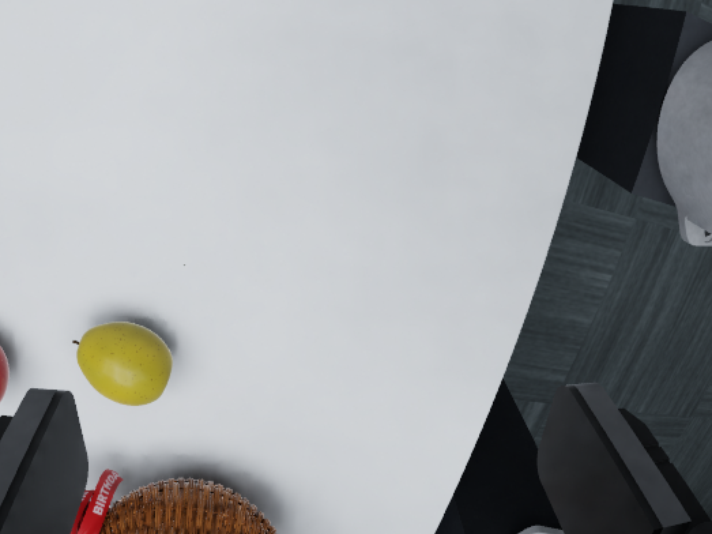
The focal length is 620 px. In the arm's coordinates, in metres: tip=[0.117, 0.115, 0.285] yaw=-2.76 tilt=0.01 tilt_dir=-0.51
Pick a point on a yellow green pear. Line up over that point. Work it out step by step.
Yellow green pear: pixel (143, 369)
Going straight down, the gripper lands at: (293, 109)
Error right in the image ≈ -0.097 m
Error up in the image ≈ -0.162 m
Image right, in the arm's axes = (cos(yaw), sin(yaw)) = (cos(-2.76), sin(-2.76)) = (-0.928, -0.372)
Image up, in the arm's axes = (-sin(yaw), cos(yaw)) = (0.372, -0.928)
Move = error right · image right + error up · image up = -0.097 · (-0.928, -0.372) + (-0.162) · (0.372, -0.928) = (0.030, 0.186) m
New position = tip + move = (0.117, 0.115) + (0.030, 0.186) = (0.147, 0.301) m
Distance to move = √(0.030² + 0.186²) = 0.188 m
Lined up already (within 0.02 m)? 0.188 ≥ 0.02, so no
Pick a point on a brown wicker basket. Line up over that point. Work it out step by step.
Brown wicker basket: pixel (158, 514)
Going straight down, the gripper lands at: (293, 109)
Error right in the image ≈ -0.096 m
Error up in the image ≈ -0.277 m
Image right, in the arm's axes = (cos(yaw), sin(yaw)) = (cos(-2.76), sin(-2.76)) = (-0.928, -0.372)
Image up, in the arm's axes = (-sin(yaw), cos(yaw)) = (0.372, -0.928)
Move = error right · image right + error up · image up = -0.096 · (-0.928, -0.372) + (-0.277) · (0.372, -0.928) = (-0.014, 0.293) m
New position = tip + move = (0.117, 0.115) + (-0.014, 0.293) = (0.103, 0.408) m
Distance to move = √((-0.014)² + 0.293²) = 0.293 m
Lined up already (within 0.02 m)? 0.293 ≥ 0.02, so no
